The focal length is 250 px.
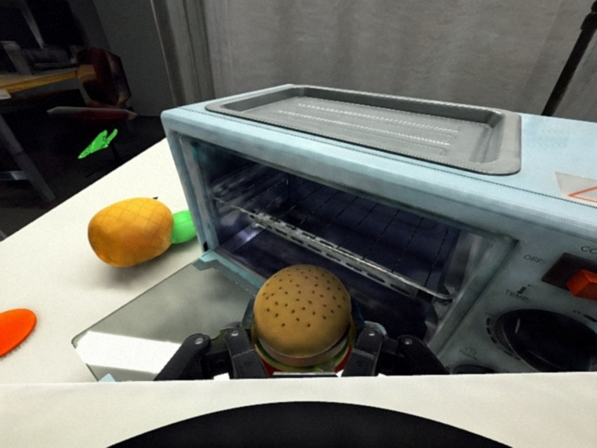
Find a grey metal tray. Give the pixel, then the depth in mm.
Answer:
(384, 120), 222 mm

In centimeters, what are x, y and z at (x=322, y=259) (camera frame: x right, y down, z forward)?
(3.0, 4.4, 31.2)

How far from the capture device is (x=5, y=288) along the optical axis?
30.5 cm

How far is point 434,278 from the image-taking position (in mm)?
283

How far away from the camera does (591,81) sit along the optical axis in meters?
0.87

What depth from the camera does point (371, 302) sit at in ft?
0.86

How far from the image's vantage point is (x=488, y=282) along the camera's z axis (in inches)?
4.91

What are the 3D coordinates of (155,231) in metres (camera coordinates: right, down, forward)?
(-0.180, 0.009, 0.313)

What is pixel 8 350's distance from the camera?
243 mm

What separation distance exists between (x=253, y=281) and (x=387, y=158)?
0.19 meters

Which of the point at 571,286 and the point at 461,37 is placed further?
the point at 461,37

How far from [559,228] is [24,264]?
52.9cm

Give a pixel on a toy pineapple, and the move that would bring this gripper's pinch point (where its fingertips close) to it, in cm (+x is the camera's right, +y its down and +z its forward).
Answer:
[120,243], offset (-21.1, -3.9, 9.9)

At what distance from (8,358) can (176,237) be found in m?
0.19

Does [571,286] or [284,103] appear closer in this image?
[571,286]

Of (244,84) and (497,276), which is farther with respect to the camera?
(244,84)

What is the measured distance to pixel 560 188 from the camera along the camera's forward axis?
0.354ft

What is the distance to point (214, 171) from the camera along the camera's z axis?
0.876ft

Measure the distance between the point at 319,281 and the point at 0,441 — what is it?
0.528 feet
